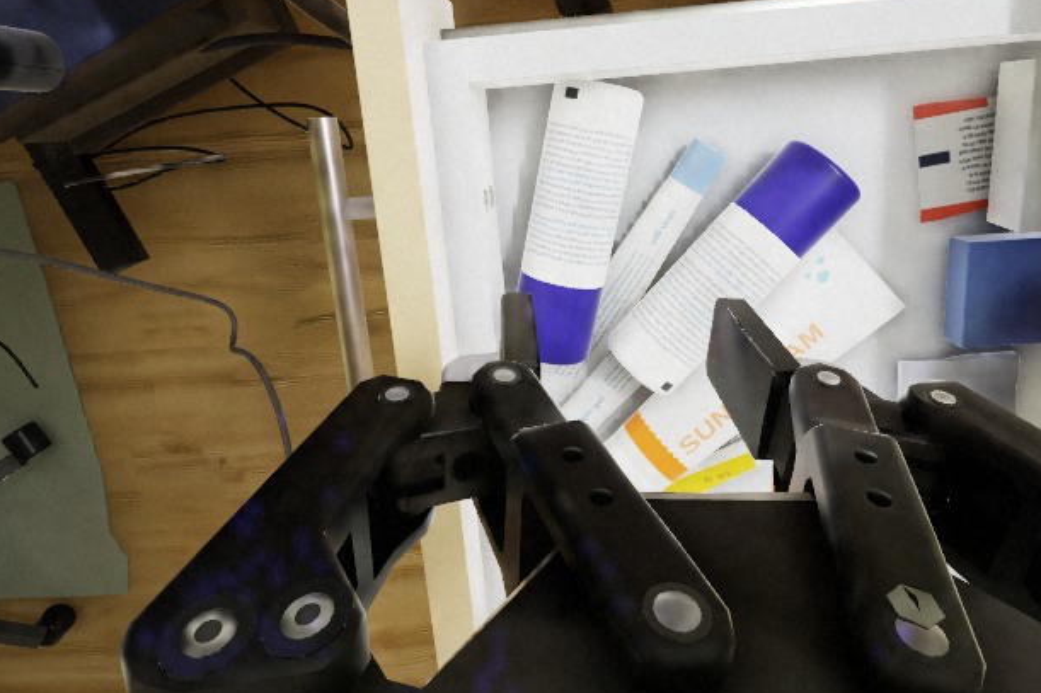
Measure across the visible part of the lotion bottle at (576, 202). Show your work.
True size ≈ 11.7 cm
Edge pixels: (545, 362), (601, 81)
Size in the image = √((601 - 545)² + (362 - 81)²) = 287 px
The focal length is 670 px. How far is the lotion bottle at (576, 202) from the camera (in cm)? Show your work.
Depth = focal length × true size / size in the image = 670 × 11.7 / 287 = 27.3 cm
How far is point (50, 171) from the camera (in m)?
0.981
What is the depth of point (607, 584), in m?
0.072
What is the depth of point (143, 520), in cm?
117.9
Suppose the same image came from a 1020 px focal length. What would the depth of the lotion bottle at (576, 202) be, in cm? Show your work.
Depth = focal length × true size / size in the image = 1020 × 11.7 / 287 = 41.6 cm
